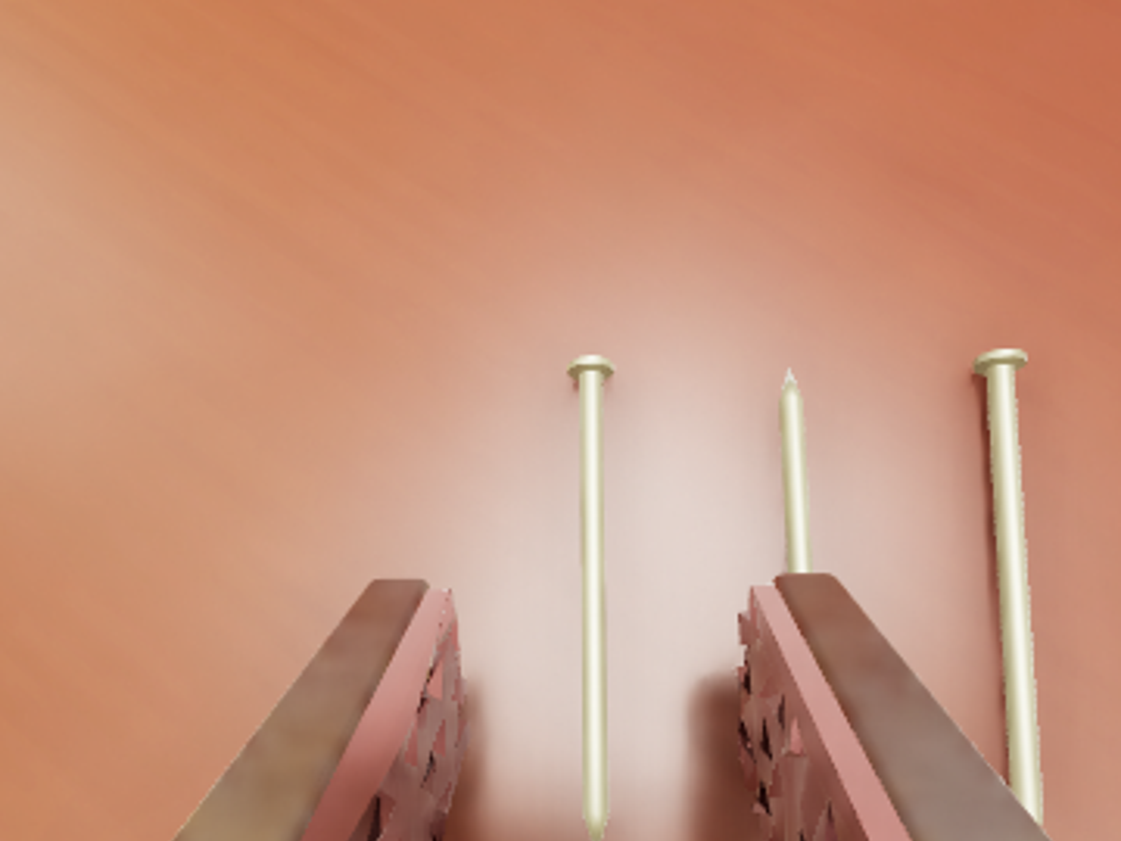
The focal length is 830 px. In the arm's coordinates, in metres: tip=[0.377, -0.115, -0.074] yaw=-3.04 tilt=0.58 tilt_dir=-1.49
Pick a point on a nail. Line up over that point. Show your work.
Nail: at (596, 792)
Going straight down, the gripper lands at: (599, 688)
Gap right in the image ≈ 0.000 m
Gap up in the image ≈ -0.012 m
Image right, in the arm's axes = (cos(yaw), sin(yaw)) = (cos(-3.04), sin(-3.04)) = (-0.995, -0.101)
Image up, in the arm's axes = (-sin(yaw), cos(yaw)) = (0.101, -0.995)
Move = gap right × image right + gap up × image up = 0.000 × (-0.995, -0.101) + (-0.012) × (0.101, -0.995) = (-0.001, 0.012) m
Goal = tip + move = (0.377, -0.115) + (-0.001, 0.012) = (0.376, -0.103) m
Length of the move = √((-0.001)² + 0.012²) = 0.012 m
Already lined up (within 0.02 m)? 0.012 < 0.02, so yes
